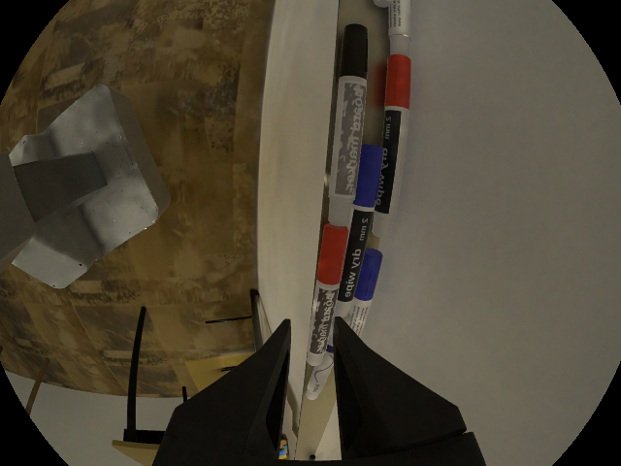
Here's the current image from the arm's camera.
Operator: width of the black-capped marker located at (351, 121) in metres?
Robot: 0.017 meters
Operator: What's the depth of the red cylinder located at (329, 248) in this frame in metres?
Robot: 0.153 meters
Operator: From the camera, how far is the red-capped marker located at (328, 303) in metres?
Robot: 0.167 meters
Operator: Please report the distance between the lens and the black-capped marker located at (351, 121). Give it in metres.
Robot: 0.125 meters
